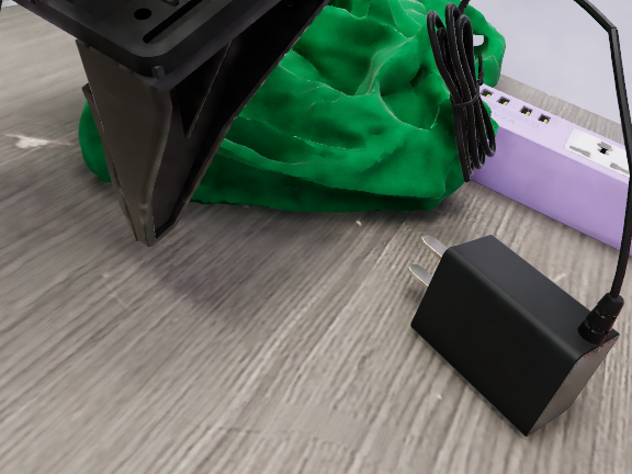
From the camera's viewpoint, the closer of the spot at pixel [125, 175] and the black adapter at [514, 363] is the spot at pixel [125, 175].
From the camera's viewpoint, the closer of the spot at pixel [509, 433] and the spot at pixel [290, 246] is the spot at pixel [509, 433].
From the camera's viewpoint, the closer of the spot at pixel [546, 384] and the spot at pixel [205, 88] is the spot at pixel [205, 88].
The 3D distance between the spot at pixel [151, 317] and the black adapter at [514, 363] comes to 4 inches.
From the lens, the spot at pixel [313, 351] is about 8 inches away.
